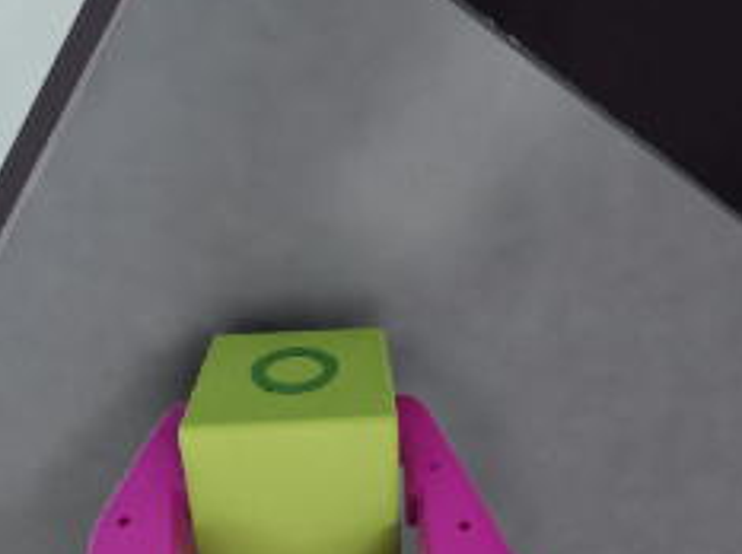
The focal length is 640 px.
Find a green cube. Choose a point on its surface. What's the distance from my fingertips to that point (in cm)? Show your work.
Where the fingertips would meet: at (312, 405), depth ≈ 11.2 cm
Green cube: at (307, 495), depth ≈ 9.3 cm
Forward = object depth − fingertip depth = 9.3 − 11.2 = -1.9 cm
Right of the fingertips ≈ 0.1 cm
Down from the fingertips ≈ 0.9 cm
Total distance = √(forward² + right² + down²) = √((-1.9)² + 0.1² + 0.9²) = 2.1 cm
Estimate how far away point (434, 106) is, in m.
0.11
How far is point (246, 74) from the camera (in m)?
0.11
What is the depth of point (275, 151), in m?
0.12
